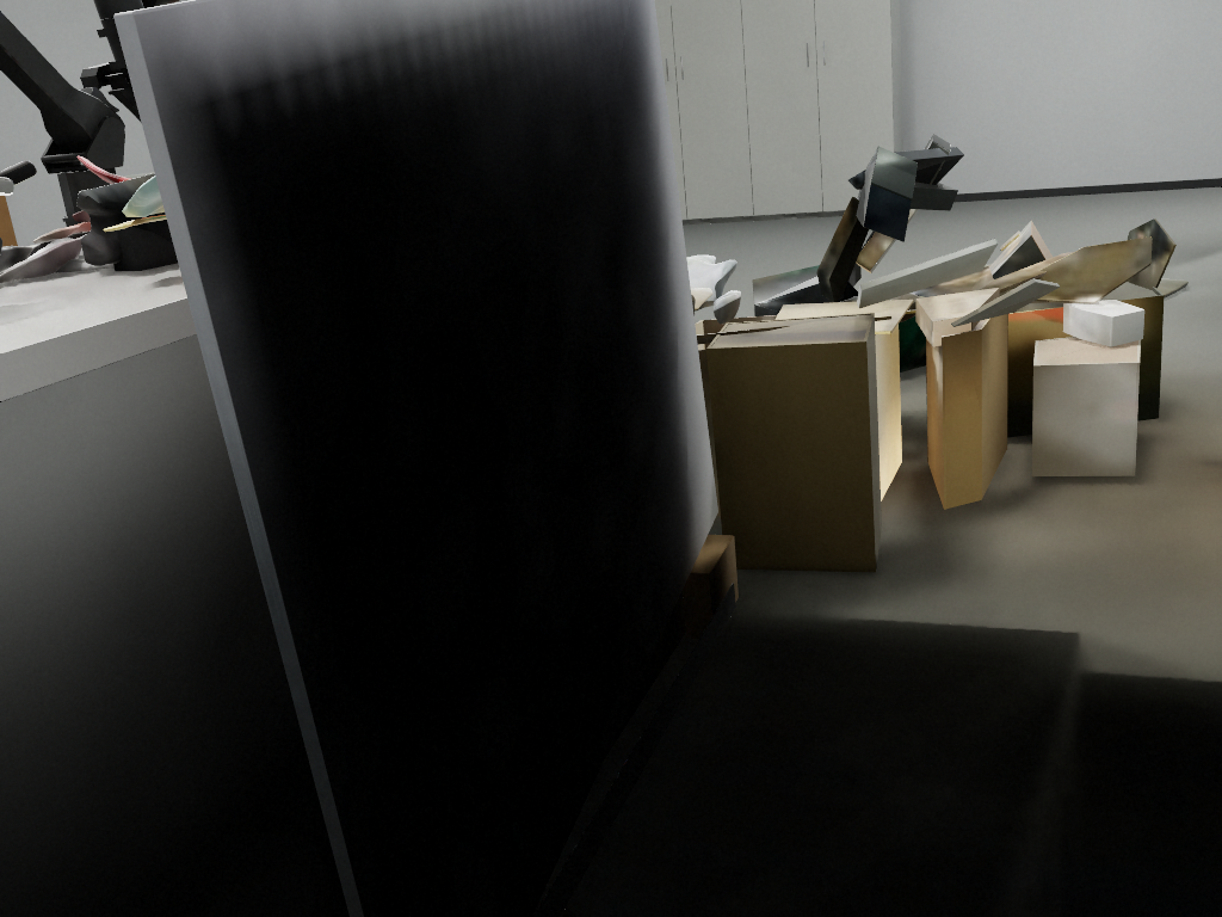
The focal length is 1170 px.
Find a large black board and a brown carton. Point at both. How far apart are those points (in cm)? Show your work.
Large black board: at (504, 227), depth: about 130.4 cm
Brown carton: at (820, 509), depth: about 228.5 cm
Gap across the image: about 63.8 cm
Depth gap = 228.5 - 130.4 = 98.1 cm
Distance = sqrt(gap across the image^2 + depth gap^2) = sqrt(63.8^2 + 98.1^2) = 117.0 cm
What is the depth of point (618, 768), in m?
1.733
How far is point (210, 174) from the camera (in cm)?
82.5
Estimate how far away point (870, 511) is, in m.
2.258
